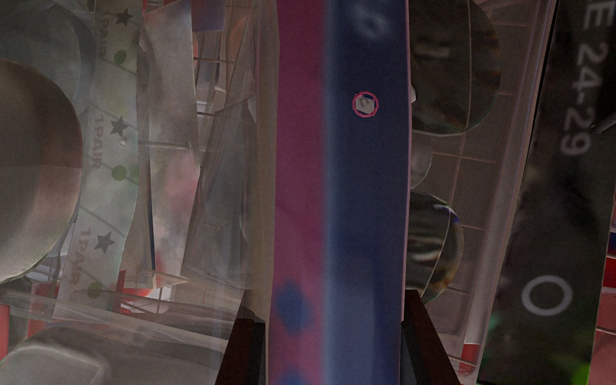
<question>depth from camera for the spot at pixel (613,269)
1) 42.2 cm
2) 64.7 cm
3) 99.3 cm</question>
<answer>1</answer>
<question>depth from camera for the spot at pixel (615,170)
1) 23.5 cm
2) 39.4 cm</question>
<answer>1</answer>
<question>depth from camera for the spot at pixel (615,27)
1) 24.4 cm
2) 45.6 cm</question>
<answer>1</answer>
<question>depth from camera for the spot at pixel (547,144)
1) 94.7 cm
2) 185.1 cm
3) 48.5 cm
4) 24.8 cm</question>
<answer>4</answer>
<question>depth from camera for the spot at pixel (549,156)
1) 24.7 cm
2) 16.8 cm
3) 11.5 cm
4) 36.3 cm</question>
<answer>1</answer>
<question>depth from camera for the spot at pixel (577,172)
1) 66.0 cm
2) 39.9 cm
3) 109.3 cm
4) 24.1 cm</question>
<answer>4</answer>
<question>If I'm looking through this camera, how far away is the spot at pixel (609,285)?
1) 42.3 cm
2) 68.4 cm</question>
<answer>1</answer>
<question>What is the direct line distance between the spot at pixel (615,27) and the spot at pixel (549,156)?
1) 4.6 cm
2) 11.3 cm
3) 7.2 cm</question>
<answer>3</answer>
